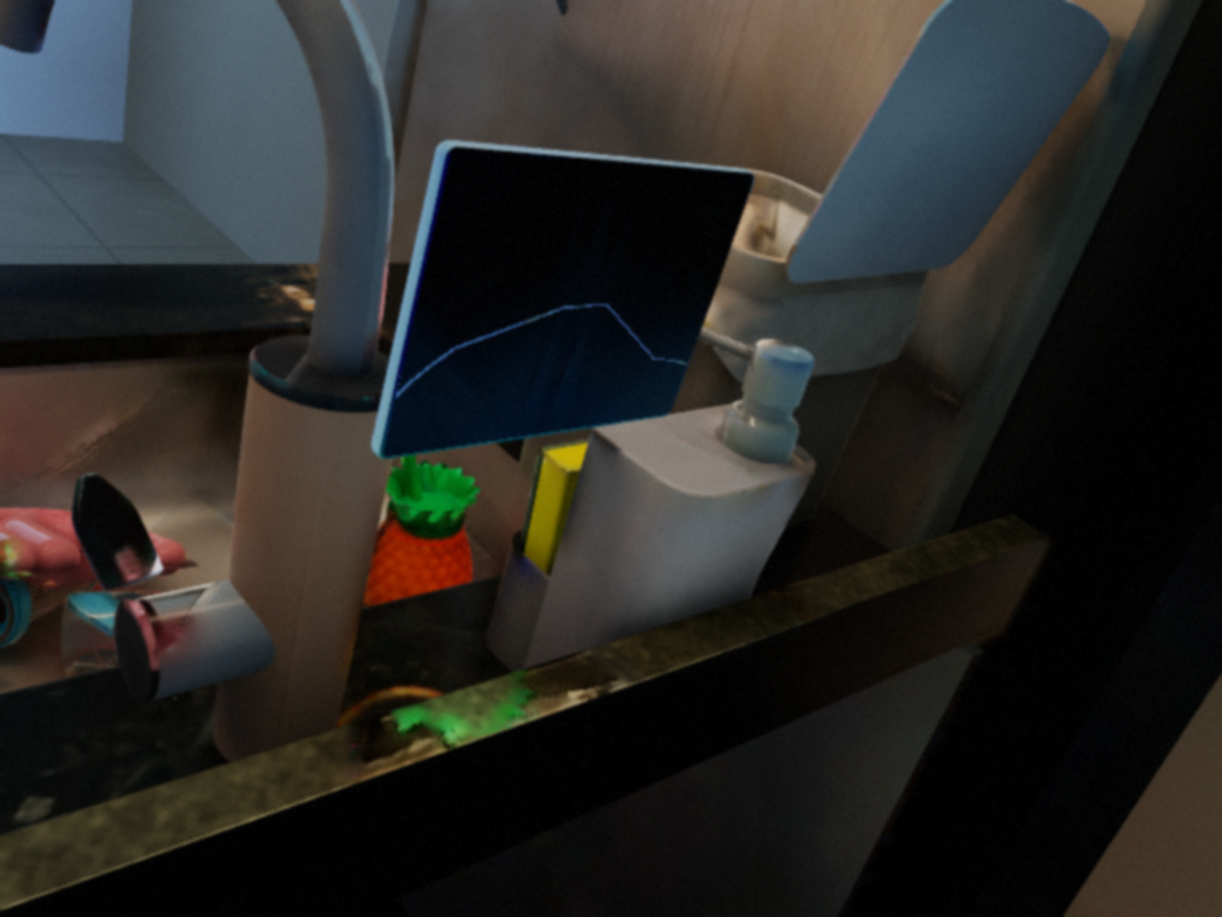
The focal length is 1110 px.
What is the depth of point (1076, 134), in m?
0.668
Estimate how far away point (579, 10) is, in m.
0.972
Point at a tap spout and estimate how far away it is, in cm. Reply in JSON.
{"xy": [358, 282], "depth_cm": 38.2}
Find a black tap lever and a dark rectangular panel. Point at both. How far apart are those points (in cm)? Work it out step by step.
Black tap lever: at (99, 530), depth ≈ 41.6 cm
Dark rectangular panel: at (544, 250), depth ≈ 31.0 cm
Offset in the image plane ≈ 19.4 cm
Depth offset = 41.6 − 31.0 = 10.6 cm
Distance = √(offset in the image plane² + depth offset²) = √(19.4² + 10.6²) = 22.1 cm
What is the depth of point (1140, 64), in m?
0.640
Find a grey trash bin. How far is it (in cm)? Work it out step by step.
Pixel: (988, 85)
Edges: (755, 295), (1089, 12)
Size in the image = √((1089 − 755)² + (295 − 12)²) = 438 px
Actual size ≈ 23.1 cm
Depth = focal length × actual size / size in the image = 1110 × 23.1 / 438 = 58.5 cm
